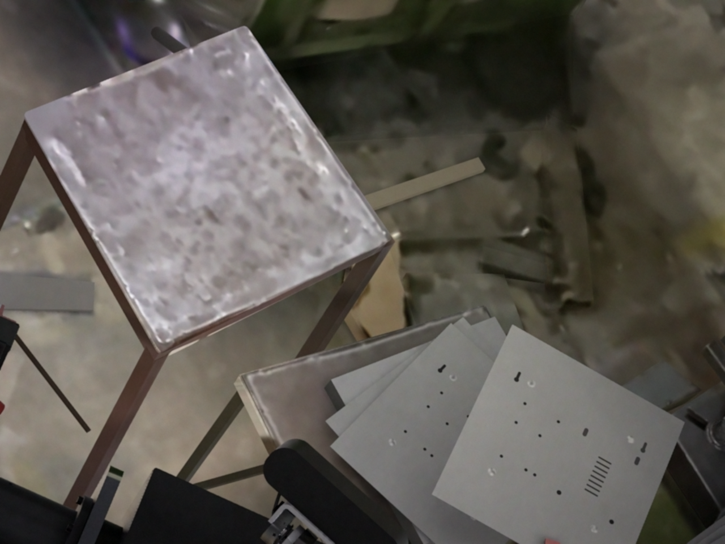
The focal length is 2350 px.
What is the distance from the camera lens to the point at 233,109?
337.2cm

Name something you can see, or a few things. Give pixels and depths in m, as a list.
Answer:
- long light brown bar (399, 194): 4.165 m
- grey metal plate (523, 431): 2.983 m
- grey strip (35, 288): 3.831 m
- empty stool (196, 202): 3.273 m

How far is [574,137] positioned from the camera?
4336mm

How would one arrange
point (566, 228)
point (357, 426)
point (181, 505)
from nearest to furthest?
point (181, 505) → point (357, 426) → point (566, 228)

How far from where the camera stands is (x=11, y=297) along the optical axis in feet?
12.49

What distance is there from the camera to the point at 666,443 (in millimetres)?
3042

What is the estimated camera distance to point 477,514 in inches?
114.34

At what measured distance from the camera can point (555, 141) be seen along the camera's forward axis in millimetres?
4319

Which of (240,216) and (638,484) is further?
(240,216)

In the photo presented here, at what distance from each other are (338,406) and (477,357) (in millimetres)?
222

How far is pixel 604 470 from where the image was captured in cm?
299.3

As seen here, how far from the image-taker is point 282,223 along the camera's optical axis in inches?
130.09

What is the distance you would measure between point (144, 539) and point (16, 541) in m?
0.13

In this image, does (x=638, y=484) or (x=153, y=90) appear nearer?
(x=638, y=484)

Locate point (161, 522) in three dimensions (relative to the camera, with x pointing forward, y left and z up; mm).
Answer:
(2309, 197, -246)

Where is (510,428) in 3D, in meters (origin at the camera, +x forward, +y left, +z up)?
(2.980, -0.188, -0.199)

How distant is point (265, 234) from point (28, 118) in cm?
36.7

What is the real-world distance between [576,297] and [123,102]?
1.15 meters
